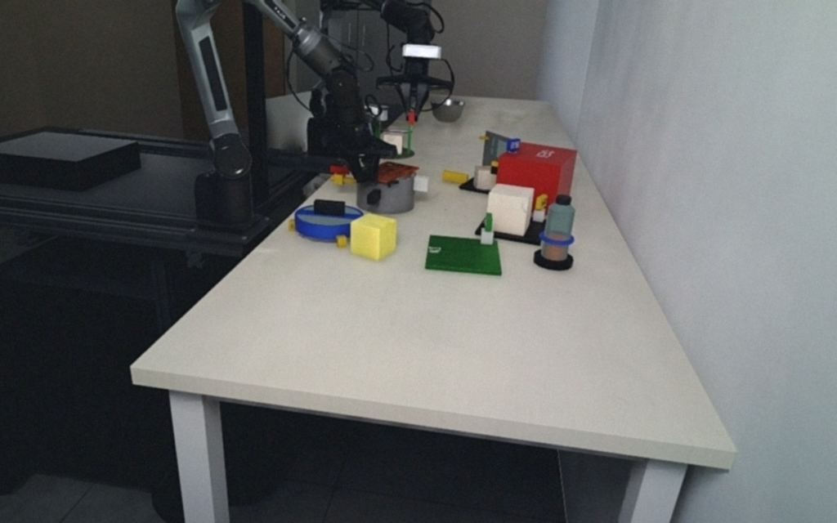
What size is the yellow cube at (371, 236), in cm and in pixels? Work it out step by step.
Real size ≈ 8.1 cm
Edges: (350, 236), (395, 236)
Apparent size = 395 − 350 = 45 px
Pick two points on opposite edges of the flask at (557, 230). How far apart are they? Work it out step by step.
Real size ≈ 13.4 cm
Edges: (551, 269), (564, 194)
Apparent size = √((564 − 551)² + (269 − 194)²) = 76 px
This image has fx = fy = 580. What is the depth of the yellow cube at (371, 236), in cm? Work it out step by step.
Depth = focal length × real size / apparent size = 580 × 8.1 / 45 = 104.4 cm
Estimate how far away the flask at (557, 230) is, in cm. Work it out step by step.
Depth = focal length × real size / apparent size = 580 × 13.4 / 76 = 102.3 cm
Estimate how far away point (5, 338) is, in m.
1.403
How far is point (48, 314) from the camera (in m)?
1.354
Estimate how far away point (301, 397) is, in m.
0.674
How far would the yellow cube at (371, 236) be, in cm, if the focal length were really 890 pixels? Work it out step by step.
Depth = focal length × real size / apparent size = 890 × 8.1 / 45 = 160.2 cm
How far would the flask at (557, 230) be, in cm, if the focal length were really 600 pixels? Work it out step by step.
Depth = focal length × real size / apparent size = 600 × 13.4 / 76 = 105.8 cm
